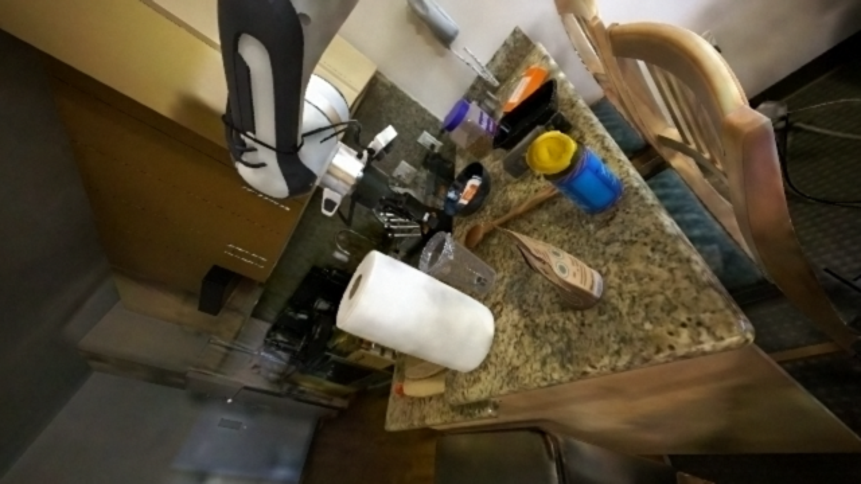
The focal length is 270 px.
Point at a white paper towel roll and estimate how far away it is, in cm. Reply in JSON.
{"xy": [376, 305], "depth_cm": 44.2}
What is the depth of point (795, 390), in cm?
43.4
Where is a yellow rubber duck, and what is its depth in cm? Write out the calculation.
Location: (541, 159)
Endpoints: (531, 143), (570, 162)
Span in the image = √((570 - 531)² + (162 - 143)²) = 43 px
Actual span ≈ 6.5 cm
Depth = focal length · actual span / span in the image = 270 · 6.5 / 43 = 40.8 cm
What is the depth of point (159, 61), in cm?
74.3
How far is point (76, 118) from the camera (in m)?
1.150
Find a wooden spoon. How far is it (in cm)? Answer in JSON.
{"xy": [476, 237], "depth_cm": 75.4}
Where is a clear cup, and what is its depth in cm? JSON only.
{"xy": [452, 257], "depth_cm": 54.3}
